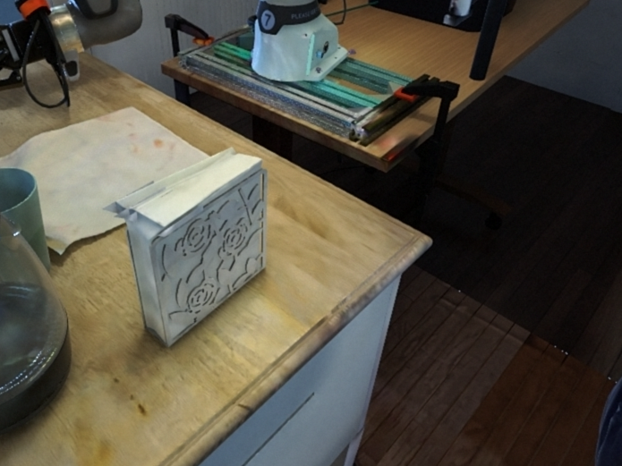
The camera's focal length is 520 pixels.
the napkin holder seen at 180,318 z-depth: 21.8 inches.
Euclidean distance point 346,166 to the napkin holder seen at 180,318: 76.0 inches.
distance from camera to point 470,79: 46.8 inches.
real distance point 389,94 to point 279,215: 17.5 inches.
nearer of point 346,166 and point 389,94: Point 389,94.
